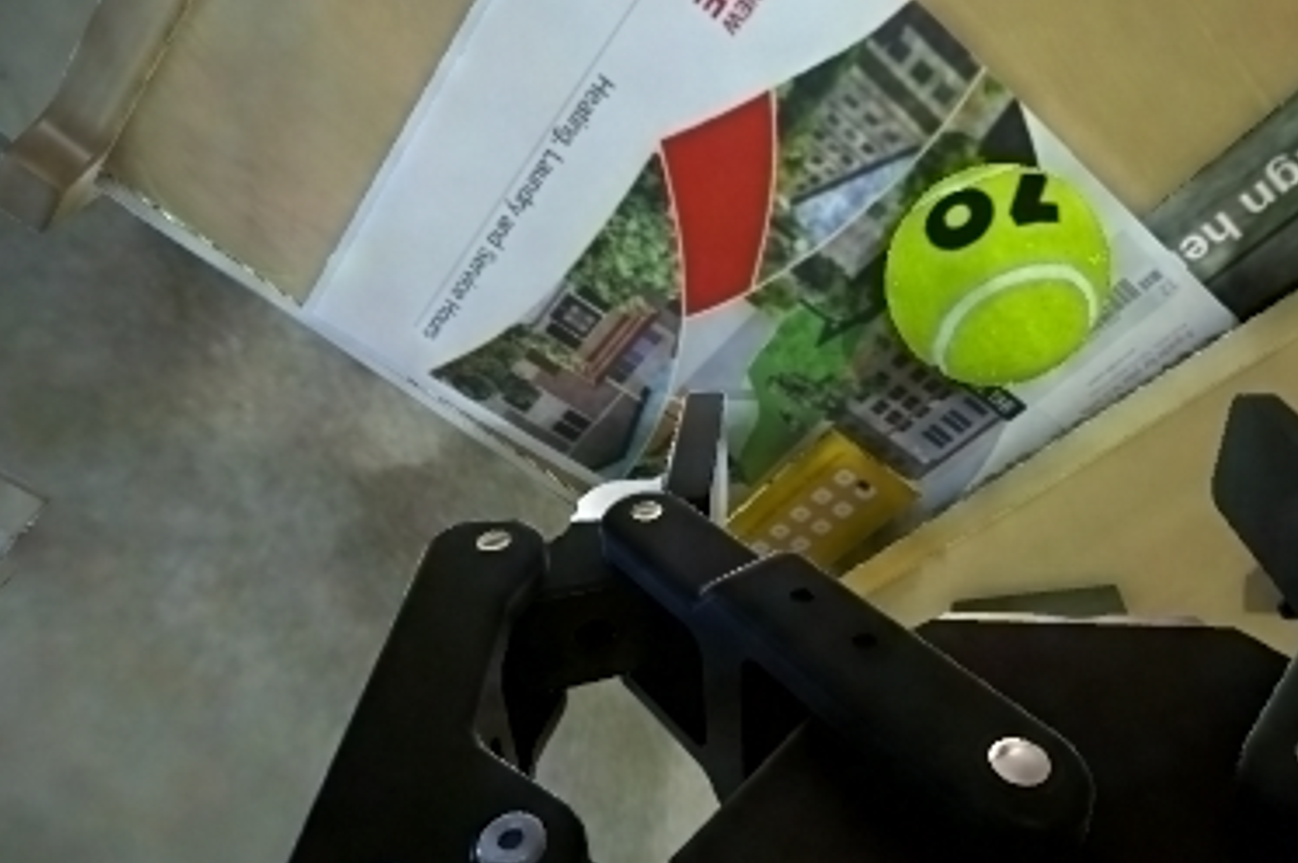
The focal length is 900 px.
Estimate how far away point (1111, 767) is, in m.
0.08
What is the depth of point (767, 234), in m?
0.31
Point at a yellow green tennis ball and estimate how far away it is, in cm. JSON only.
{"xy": [1031, 238], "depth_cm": 24.2}
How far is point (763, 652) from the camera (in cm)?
8.8
